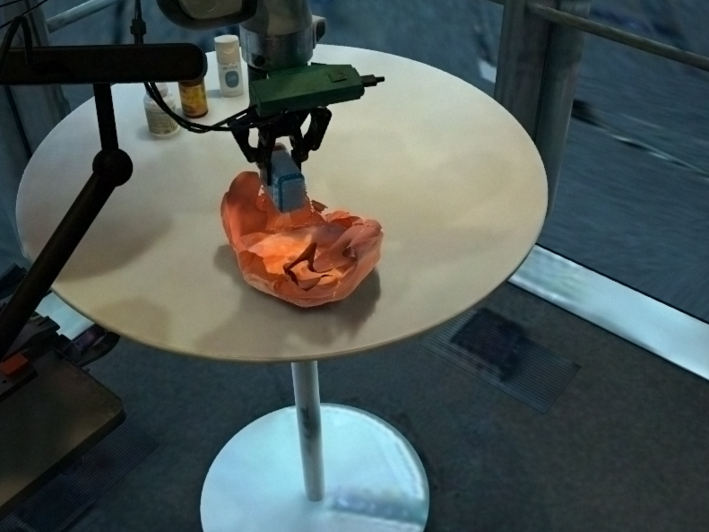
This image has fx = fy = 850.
Operator: Work out which of point <259, 474> and the brown bottle near <198, 98> is closer to the camera.
Robot: the brown bottle near <198, 98>
Operator: How far away does the white container near <230, 73> sit from the point where this was shot in feet?
Robot: approximately 5 feet
Operator: Depth reading at point <134, 363> in feet?
Robot: approximately 8 feet
Operator: Please tell me the depth of the orange container near <322, 269> as seen from the camera. Give it in feet.
Robot: approximately 4 feet
Operator: Tell me how far into the scene point <248, 291> sits, measured from the camera. Give it in feet.
Robot: approximately 4 feet
Operator: Checking: how far is the orange container near <322, 269> from the brown bottle near <198, 98> in feet?
Robot: approximately 2 feet
Operator: Estimate how far from the lens point <280, 280> is. Give it in feet.
Robot: approximately 4 feet
Operator: Report the depth value at point <470, 475>. Give it in feet.
Robot: approximately 7 feet
